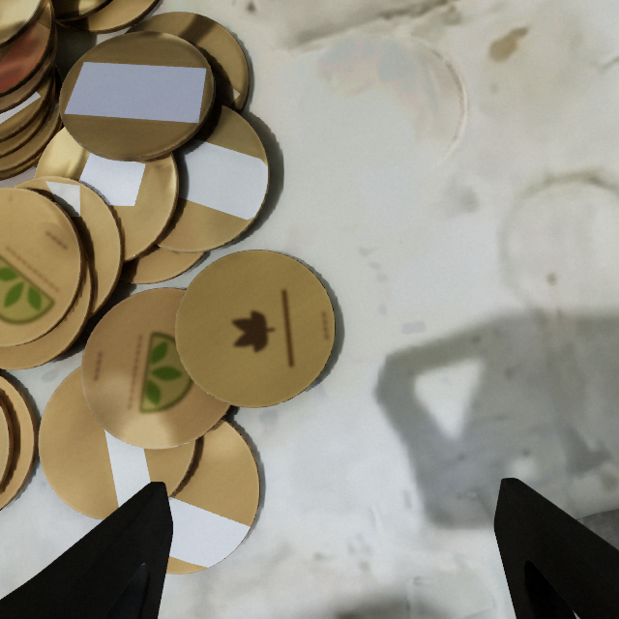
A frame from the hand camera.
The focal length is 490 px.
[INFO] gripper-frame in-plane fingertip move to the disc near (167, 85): left 5.7 cm; up 7.8 cm
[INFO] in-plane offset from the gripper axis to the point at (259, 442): left 2.3 cm; down 3.5 cm
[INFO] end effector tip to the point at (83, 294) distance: 11.5 cm
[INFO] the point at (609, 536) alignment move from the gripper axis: right 9.2 cm; down 5.4 cm
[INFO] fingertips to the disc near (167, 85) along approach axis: 11.6 cm
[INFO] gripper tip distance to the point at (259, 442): 7.3 cm
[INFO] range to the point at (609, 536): 15.8 cm
